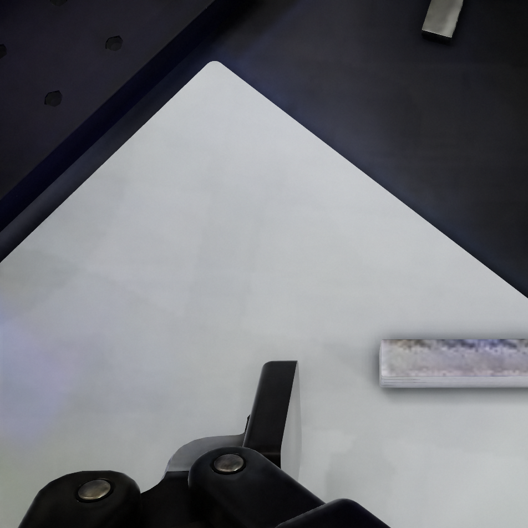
How far ahead of the fingertips is the grey metal bar located at x=438, y=24, measured along the gripper's pointing direction?

10.5 cm

Compute the distance along the gripper's forward axis from the finger tips to point x=384, y=98.

9.4 cm

wrist view, how much up or down to line the jaws with the grey metal bar located at x=438, y=24?

7.5 cm up

To center the gripper on point x=384, y=98, go left or right?

Left

Moving forward 3 cm along where it's aimed, does the hand stay short of point x=177, y=244?

Yes

